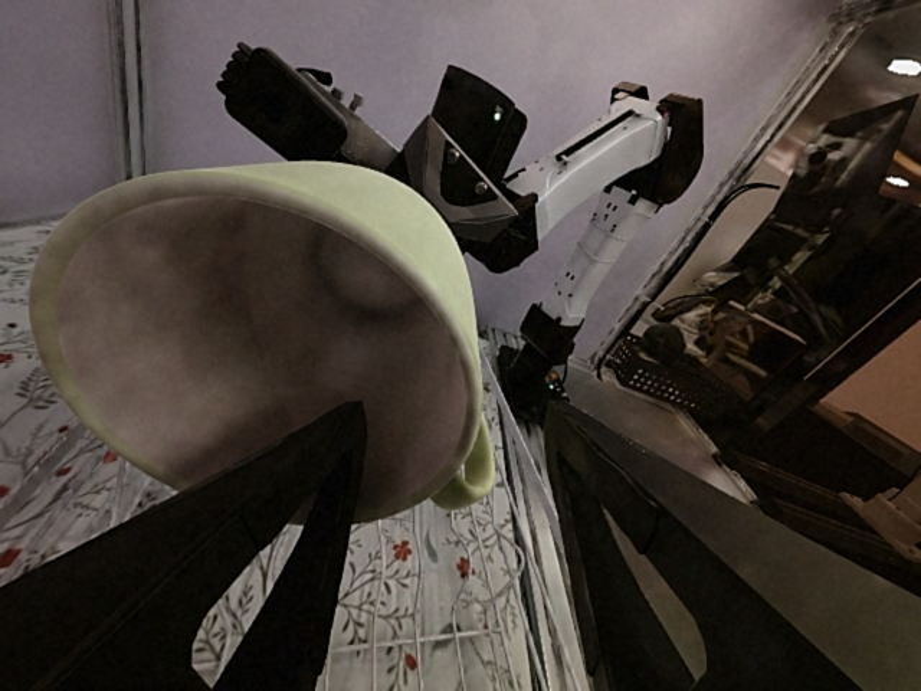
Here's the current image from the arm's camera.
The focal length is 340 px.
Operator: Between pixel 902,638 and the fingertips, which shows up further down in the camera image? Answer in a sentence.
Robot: Pixel 902,638 is further down in the camera image.
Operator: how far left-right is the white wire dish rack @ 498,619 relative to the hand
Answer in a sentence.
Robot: The arm's lateral step to align the jaws with the white wire dish rack @ 498,619 is 32 mm right.
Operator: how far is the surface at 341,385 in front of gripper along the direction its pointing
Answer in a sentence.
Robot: The remaining forward travel before the fingers are even with the surface at 341,385 is 34 mm.
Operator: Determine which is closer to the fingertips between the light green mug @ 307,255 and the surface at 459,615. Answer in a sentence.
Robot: Out of the light green mug and the surface at 459,615, the TCP is closer to the light green mug.
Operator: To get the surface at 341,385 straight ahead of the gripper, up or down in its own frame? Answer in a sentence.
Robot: To aim directly at the surface at 341,385, the end effector must shift, in its own frame, down.
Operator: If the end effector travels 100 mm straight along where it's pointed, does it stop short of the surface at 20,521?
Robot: no
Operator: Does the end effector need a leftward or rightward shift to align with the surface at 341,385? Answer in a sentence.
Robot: To grasp the surface at 341,385, the jaws have to slide left.
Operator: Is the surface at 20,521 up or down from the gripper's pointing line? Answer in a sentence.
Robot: For pointing at the surface at 20,521, the required vertical shift in the gripper's frame is down.
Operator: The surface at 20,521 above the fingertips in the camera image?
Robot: No.
